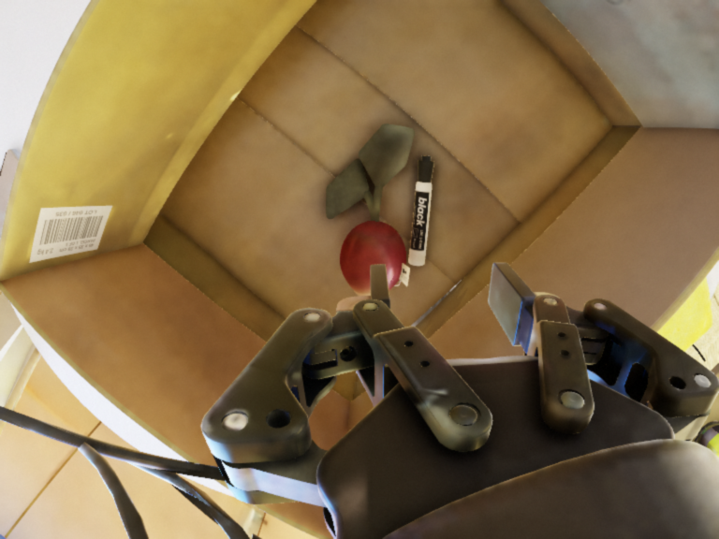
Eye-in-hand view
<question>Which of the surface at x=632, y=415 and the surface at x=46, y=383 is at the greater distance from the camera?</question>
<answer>the surface at x=46, y=383</answer>
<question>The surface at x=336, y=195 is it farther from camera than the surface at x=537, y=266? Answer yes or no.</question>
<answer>yes</answer>
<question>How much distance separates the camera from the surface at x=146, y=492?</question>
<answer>roughly 116.9 cm</answer>
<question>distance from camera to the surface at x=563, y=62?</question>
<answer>roughly 33.0 cm</answer>
